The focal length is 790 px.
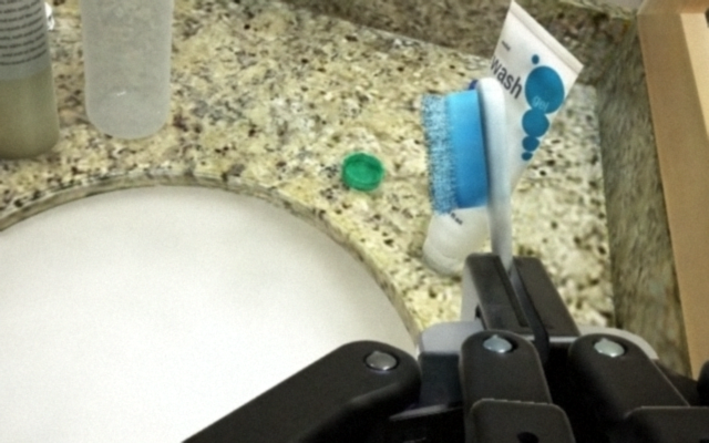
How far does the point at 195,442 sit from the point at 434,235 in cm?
44.0

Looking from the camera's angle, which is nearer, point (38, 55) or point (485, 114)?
point (485, 114)

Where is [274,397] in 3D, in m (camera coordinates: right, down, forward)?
(-0.011, 0.023, 0.105)

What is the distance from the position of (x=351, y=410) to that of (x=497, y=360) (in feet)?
0.079

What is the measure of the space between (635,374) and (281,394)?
0.051 meters

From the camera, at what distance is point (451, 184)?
0.496 ft

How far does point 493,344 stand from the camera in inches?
4.68

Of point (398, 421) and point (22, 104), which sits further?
point (22, 104)

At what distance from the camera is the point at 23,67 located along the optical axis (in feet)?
1.596

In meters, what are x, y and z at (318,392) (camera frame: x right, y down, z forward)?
(-0.005, 0.023, 0.107)

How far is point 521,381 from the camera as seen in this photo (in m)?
0.110

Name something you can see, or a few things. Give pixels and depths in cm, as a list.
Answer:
- translucent plastic bottle (143, 101): 54.3 cm
- toothbrush (469, 166): 15.0 cm

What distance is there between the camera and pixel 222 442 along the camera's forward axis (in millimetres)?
96

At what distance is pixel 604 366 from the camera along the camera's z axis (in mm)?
115

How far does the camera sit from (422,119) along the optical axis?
0.505 ft

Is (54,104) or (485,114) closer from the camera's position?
(485,114)

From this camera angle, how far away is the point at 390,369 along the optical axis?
11.3 cm
